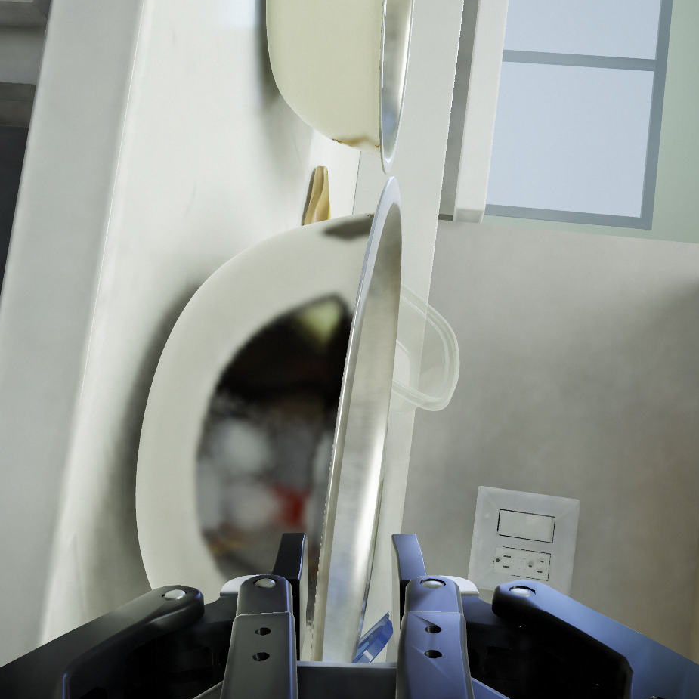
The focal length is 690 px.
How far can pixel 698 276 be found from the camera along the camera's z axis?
2.850 ft

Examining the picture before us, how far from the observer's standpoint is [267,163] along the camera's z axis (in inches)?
18.39

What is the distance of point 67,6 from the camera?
0.888ft

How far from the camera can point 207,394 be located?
26.3cm

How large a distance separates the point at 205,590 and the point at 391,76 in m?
0.422

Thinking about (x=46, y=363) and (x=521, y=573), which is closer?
(x=46, y=363)

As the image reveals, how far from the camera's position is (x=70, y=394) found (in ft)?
0.829

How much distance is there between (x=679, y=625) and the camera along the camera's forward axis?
0.825 m

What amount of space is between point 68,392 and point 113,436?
0.036m

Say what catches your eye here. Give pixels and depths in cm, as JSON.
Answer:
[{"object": "bowl", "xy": [364, 69], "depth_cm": 39.4}, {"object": "wooden spoon", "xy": [320, 203], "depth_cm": 63.7}]

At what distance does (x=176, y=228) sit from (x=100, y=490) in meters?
0.123

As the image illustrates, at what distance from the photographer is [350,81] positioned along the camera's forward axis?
0.403 metres

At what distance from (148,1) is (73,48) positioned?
0.111ft

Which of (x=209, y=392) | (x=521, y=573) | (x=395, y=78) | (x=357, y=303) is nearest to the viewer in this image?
(x=357, y=303)

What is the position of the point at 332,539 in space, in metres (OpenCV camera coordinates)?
(-0.006, 0.063, 0.228)

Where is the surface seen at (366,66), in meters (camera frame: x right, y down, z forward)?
(0.009, -0.158, 0.393)

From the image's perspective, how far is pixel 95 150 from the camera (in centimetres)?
26.3

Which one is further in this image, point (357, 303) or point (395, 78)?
point (395, 78)
